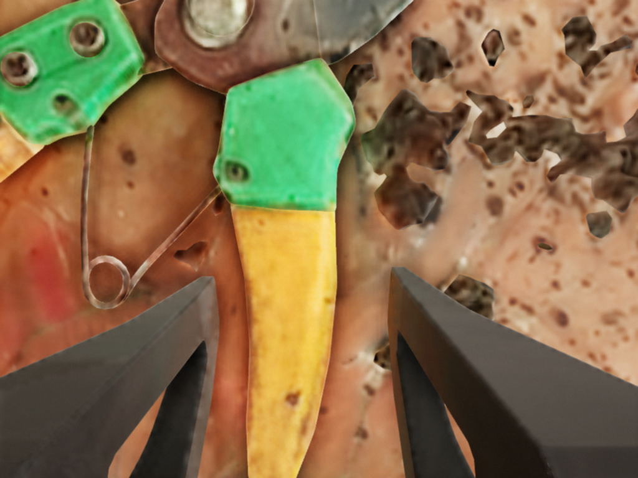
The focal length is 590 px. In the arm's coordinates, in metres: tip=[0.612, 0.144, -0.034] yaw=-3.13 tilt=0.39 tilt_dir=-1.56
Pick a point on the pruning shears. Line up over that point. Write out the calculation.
Pruning shears: at (61, 95)
Spot straight below the gripper: (303, 288)
Offset right in the image ≈ -0.048 m
Offset up in the image ≈ 0.042 m
Image right, in the arm's axes = (cos(yaw), sin(yaw)) = (cos(-3.13), sin(-3.13)) = (-1.000, -0.012)
Image up, in the arm's axes = (-sin(yaw), cos(yaw)) = (0.012, -1.000)
Move = offset right × image right + offset up × image up = -0.048 × (-1.000, -0.012) + 0.042 × (0.012, -1.000) = (0.049, -0.041) m
Target = tip + move = (0.612, 0.144) + (0.049, -0.041) = (0.661, 0.103) m
Distance to move = √(0.049² + (-0.041)²) = 0.064 m
Lined up already (within 0.02 m)? 0.064 ≥ 0.02, so no
